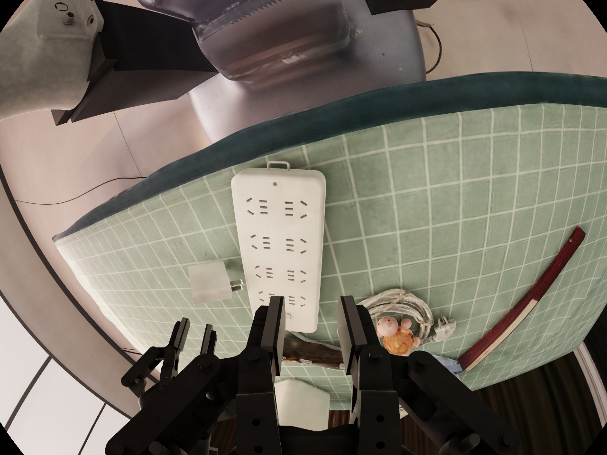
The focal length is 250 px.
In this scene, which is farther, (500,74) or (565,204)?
(565,204)

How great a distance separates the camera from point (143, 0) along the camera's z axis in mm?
151

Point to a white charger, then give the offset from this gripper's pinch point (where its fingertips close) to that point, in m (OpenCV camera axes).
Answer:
(214, 280), offset (-0.114, 0.018, 0.164)

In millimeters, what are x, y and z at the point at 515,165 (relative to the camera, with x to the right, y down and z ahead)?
(234, -69, 198)

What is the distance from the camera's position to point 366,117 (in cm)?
21.0

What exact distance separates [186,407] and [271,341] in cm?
4.4

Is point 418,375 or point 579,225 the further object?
point 579,225

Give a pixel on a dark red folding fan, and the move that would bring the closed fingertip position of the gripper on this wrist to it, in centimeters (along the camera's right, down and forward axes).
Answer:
(504, 327), offset (33.5, 12.2, 17.4)

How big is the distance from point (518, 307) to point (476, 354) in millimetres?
119

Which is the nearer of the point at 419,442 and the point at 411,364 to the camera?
the point at 411,364

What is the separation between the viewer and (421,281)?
0.294 meters

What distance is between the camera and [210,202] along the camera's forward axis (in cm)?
28.1

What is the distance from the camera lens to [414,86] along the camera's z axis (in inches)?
7.35

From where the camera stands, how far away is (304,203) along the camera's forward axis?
0.232 meters

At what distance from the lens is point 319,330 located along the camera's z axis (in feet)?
1.220

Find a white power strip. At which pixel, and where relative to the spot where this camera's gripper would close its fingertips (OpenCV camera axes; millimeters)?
[288,222], offset (-19, -51, 119)

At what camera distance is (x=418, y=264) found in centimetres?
28.1

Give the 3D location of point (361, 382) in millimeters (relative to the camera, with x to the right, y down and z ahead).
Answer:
(20, 54, 73)

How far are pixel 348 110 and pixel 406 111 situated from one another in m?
0.055

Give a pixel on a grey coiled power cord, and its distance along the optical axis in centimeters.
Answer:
[399,294], 29.7 centimeters

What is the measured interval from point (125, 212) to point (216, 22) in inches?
12.61
